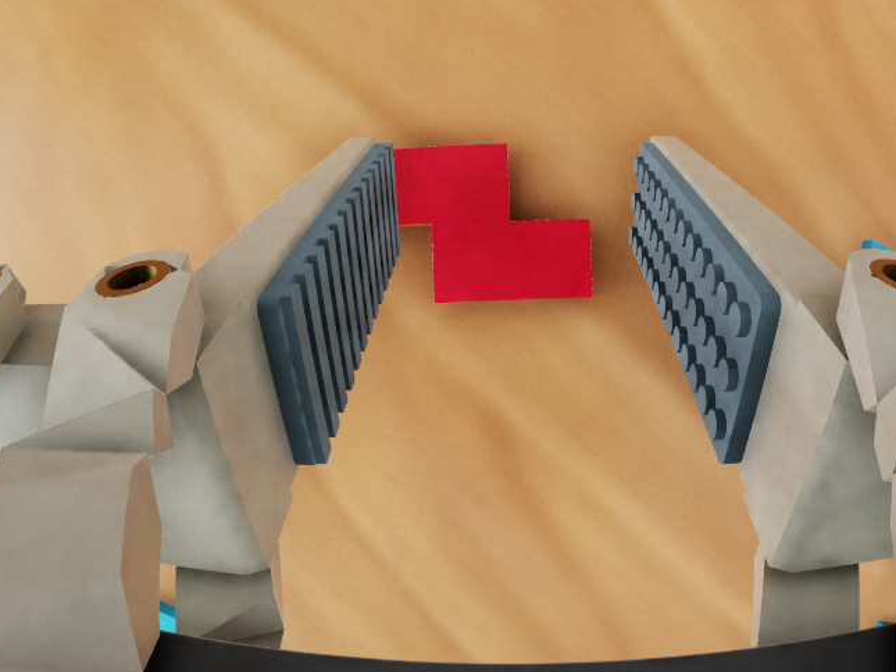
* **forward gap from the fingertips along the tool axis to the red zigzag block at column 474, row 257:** 1 cm.
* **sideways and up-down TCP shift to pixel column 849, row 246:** Right 7 cm; down 1 cm.
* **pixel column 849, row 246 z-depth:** 12 cm.
